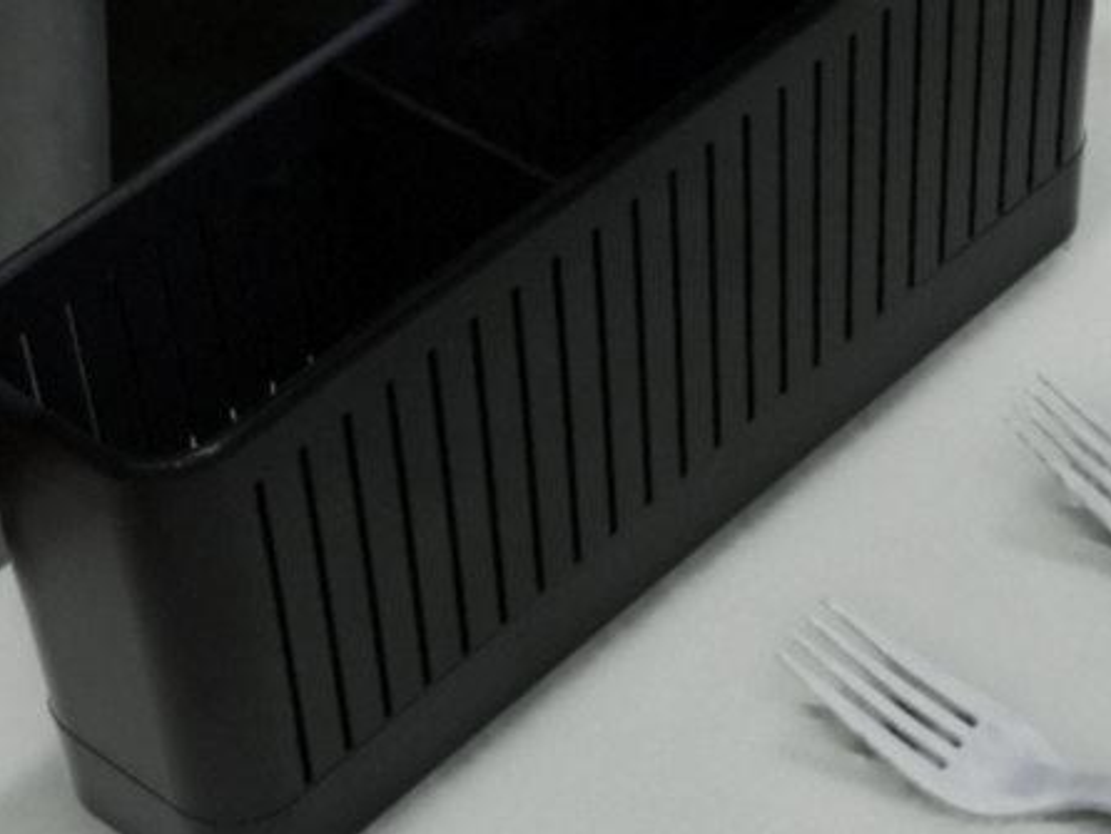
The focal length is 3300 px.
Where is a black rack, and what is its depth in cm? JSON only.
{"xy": [484, 245], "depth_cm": 54.2}
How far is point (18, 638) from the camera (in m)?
0.64
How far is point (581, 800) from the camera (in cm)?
60.4
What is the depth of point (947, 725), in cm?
60.2
